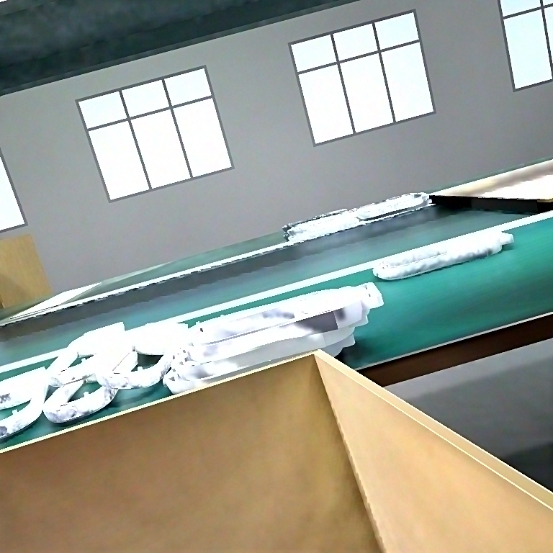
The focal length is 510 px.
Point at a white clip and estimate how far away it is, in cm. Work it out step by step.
Pixel: (323, 307)
Endpoints: (181, 349), (382, 297)
Apparent span = sqrt((382 - 181)^2 + (349 - 297)^2) = 208 px
True span: about 16.6 cm
Distance = focal length * true span / apparent span = 510 * 16.6 / 208 = 40.7 cm
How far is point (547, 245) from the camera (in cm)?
59.1
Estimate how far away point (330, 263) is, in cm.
84.2
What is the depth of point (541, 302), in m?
0.426
